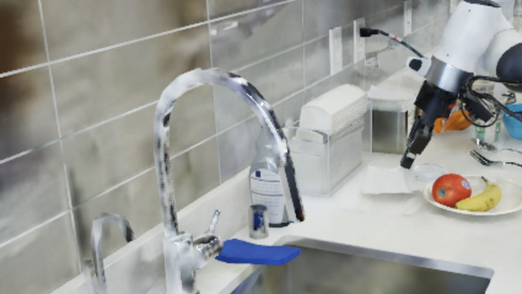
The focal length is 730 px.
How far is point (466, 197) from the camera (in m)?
1.479
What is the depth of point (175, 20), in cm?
119.7
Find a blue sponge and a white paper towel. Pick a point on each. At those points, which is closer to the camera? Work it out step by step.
Blue sponge: pixel (258, 255), depth ≈ 131.2 cm
White paper towel: pixel (398, 193), depth ≈ 160.0 cm
Compare the depths: 131.2 < 160.0
Closer: blue sponge
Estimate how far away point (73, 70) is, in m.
0.997
